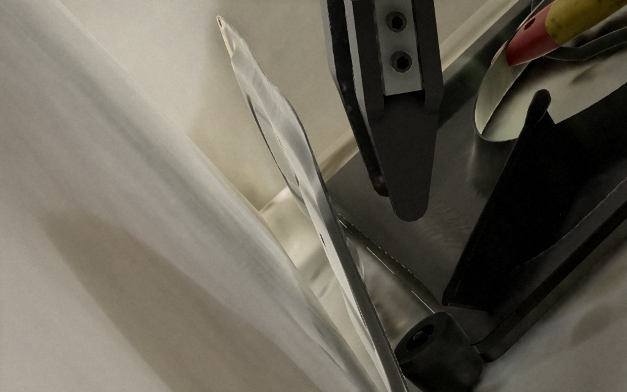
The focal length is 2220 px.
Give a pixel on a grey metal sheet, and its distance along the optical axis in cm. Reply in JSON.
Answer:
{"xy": [313, 196], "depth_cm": 59.3}

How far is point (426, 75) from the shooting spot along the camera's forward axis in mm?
542

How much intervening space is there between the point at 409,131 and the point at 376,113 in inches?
0.42

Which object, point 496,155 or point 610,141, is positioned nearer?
point 610,141

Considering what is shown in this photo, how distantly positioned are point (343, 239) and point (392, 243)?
14.0 cm

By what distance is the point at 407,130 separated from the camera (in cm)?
55.1

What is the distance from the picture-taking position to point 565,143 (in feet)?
2.091

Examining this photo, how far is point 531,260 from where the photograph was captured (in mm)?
597

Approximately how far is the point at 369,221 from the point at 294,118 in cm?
12.6

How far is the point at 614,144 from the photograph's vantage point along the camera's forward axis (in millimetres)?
628

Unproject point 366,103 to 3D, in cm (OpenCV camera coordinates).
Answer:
(1.3, -2.3, 54.2)

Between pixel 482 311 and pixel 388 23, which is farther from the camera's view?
pixel 482 311

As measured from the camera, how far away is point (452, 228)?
2.202ft

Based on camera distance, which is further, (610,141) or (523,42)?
(523,42)

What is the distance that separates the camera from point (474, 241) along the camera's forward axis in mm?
595

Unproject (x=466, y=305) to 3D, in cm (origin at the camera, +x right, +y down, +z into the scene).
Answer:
(4.0, 2.9, 58.5)

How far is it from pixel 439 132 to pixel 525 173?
0.139 meters

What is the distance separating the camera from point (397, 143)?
552 millimetres
